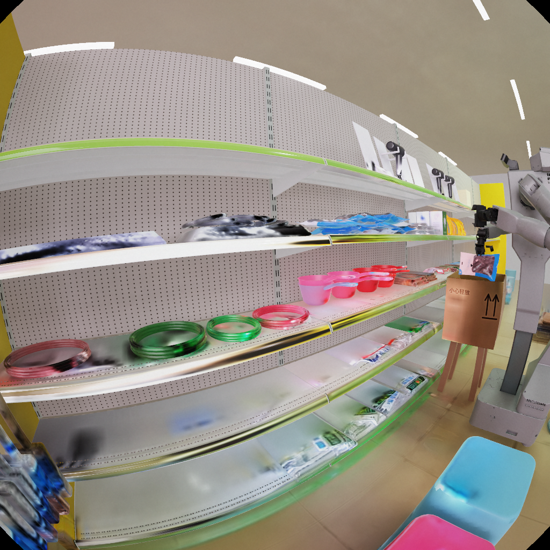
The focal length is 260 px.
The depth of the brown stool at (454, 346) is 5 ft.
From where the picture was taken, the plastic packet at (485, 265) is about 4 ft away.
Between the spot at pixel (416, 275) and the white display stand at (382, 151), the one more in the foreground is the white display stand at (382, 151).
